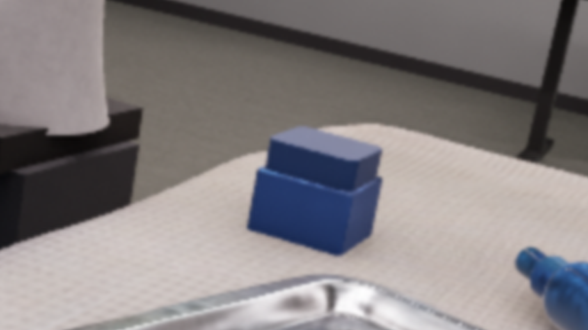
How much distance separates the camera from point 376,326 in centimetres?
61.8

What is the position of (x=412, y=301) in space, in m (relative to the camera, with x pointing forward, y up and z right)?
(0.626, -0.070, 0.061)

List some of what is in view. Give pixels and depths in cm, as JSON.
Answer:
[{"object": "dark blue box", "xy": [316, 209], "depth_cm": 72.7}]

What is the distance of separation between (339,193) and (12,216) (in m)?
0.220

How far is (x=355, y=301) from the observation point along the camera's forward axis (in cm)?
63.1

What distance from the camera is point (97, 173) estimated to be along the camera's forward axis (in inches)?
33.99

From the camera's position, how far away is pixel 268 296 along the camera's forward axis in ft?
1.959

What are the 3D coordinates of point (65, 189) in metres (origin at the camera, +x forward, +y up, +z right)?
(0.830, -0.016, -0.154)

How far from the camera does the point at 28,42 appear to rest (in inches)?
31.45

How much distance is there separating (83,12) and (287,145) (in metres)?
0.185

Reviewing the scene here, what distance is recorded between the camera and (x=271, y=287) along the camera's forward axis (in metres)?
0.609

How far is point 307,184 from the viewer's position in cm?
72.7

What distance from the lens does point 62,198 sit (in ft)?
2.724
